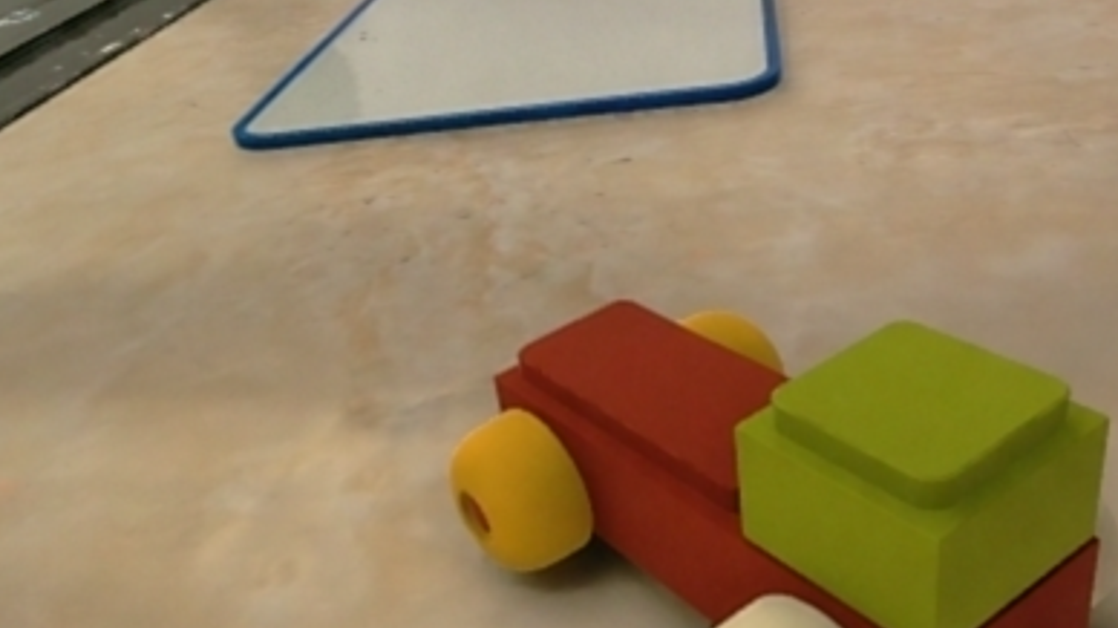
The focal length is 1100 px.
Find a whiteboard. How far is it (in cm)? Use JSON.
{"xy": [687, 15], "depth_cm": 46.9}
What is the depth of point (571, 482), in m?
0.18
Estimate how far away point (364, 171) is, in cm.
38.6
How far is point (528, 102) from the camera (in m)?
0.41
